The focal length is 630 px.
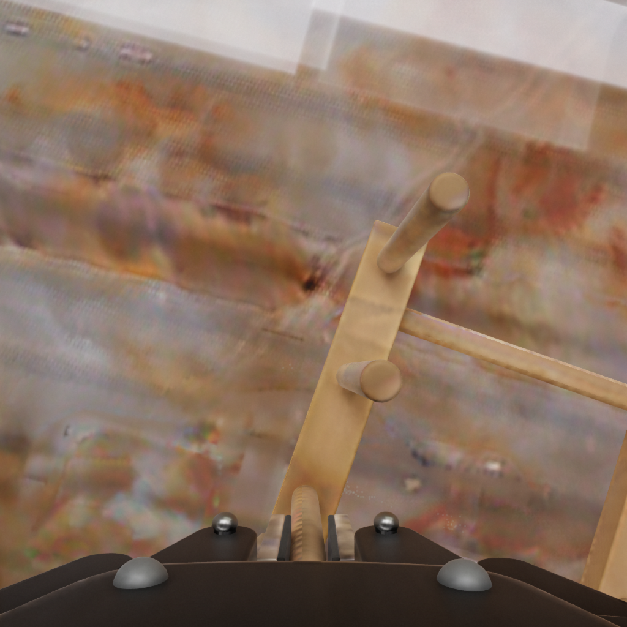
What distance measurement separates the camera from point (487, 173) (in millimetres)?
310

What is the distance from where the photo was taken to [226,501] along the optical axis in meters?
0.296

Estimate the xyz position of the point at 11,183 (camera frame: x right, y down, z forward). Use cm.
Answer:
(-14.9, -6.4, 30.8)

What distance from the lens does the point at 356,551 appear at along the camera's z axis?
0.363 ft

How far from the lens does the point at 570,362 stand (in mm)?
303

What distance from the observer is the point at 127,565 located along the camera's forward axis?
0.061 metres

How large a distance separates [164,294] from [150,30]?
0.439ft

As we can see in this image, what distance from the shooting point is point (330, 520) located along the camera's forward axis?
153 millimetres

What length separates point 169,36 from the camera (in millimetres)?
315

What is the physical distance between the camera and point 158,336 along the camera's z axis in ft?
0.993

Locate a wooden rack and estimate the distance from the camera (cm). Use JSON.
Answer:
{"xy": [343, 390], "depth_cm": 22.1}

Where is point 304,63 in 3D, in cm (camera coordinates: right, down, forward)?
(-0.5, -12.5, 31.4)

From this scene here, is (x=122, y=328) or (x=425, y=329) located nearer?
(x=425, y=329)

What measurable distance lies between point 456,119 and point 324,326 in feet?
0.403

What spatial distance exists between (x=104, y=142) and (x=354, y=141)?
12.4 centimetres

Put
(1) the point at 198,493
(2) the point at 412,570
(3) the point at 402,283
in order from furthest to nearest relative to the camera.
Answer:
(1) the point at 198,493 > (3) the point at 402,283 > (2) the point at 412,570

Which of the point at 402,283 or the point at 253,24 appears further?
the point at 253,24
